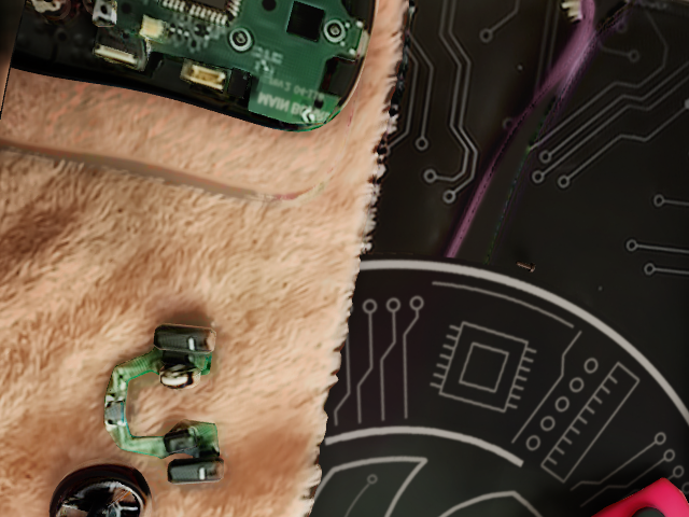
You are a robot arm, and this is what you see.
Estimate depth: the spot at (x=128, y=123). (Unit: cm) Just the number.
14.8
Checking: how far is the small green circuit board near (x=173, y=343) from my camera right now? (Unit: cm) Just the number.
14.5
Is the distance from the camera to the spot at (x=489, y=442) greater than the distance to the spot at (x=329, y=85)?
yes
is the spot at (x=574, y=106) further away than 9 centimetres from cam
yes
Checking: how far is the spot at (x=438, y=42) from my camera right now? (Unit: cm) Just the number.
16.3
